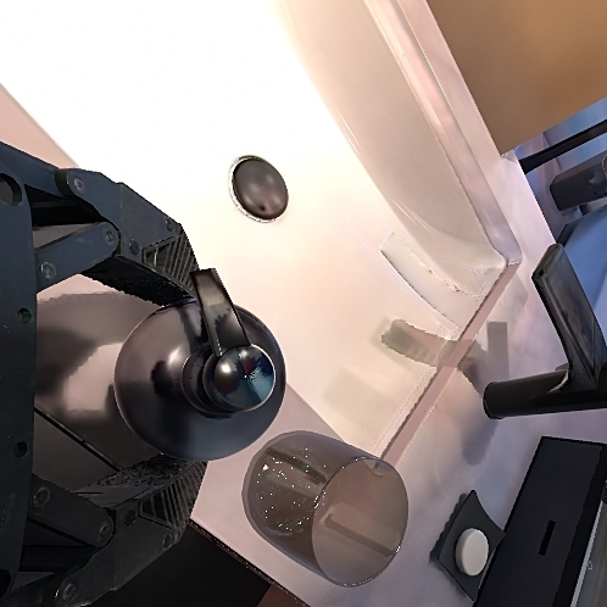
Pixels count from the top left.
From the camera's viewpoint, the farther of the black soap dispenser @ (217, 360) and the black tap @ (558, 290) is the black tap.
Taking depth into account, the stemless drinking glass @ (355, 519) and the dark square soap dish @ (472, 508) are nineteen centimetres apart.
Along the depth axis, the dark square soap dish @ (472, 508) lies beyond the stemless drinking glass @ (355, 519) by eleven centimetres.
